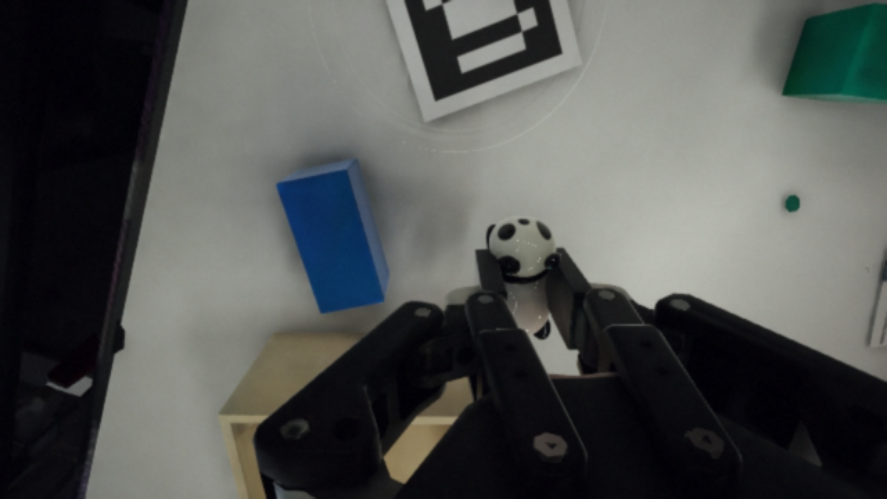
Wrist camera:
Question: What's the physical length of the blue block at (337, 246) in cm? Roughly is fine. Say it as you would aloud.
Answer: Six centimetres.

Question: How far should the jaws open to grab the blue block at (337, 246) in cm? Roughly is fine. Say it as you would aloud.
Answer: Four centimetres.

